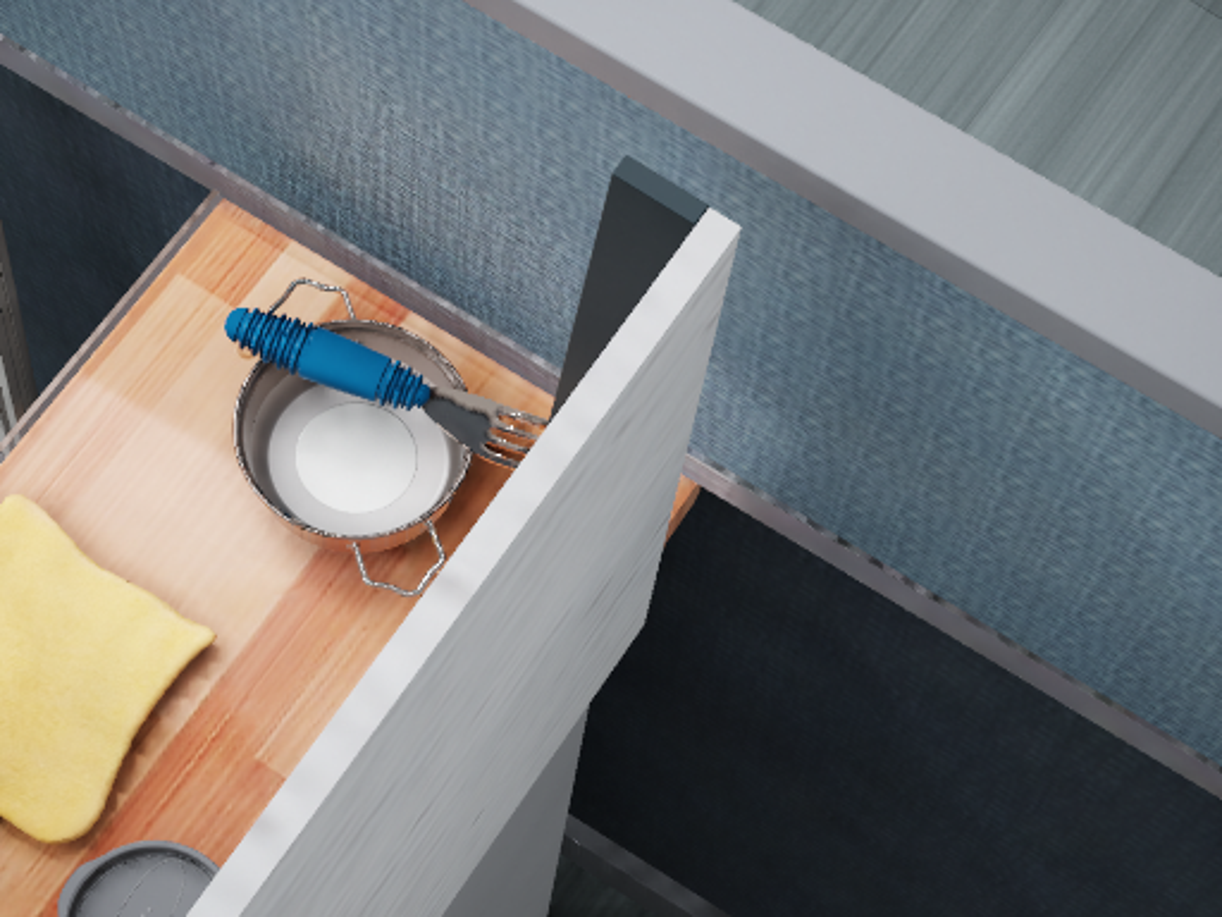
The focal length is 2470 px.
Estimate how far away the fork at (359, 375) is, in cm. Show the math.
Real size ≈ 12.4 cm
Endpoints: (224, 320), (497, 432)
Size in the image = √((497 − 224)² + (432 − 320)²) = 295 px
Distance = focal length × real size / size in the image = 2470 × 12.4 / 295 = 103.8 cm
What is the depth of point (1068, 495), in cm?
90.4
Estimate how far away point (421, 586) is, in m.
1.026
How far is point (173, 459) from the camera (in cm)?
107.1
